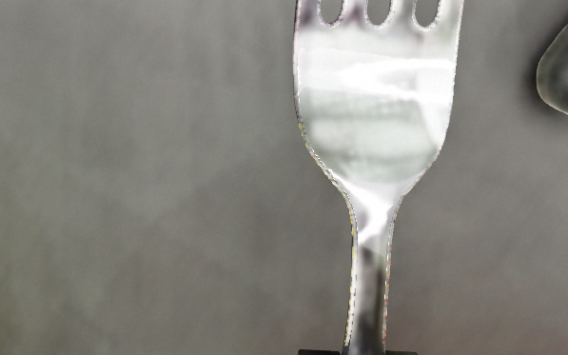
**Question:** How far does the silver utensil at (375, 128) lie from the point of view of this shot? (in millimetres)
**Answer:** 162 mm

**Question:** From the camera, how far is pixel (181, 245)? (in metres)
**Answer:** 0.235 m

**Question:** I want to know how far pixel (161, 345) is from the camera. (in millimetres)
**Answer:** 241 mm

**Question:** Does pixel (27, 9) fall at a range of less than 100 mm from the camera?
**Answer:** nope

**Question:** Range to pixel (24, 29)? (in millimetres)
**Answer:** 220 mm

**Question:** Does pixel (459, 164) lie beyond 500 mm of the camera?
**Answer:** nope

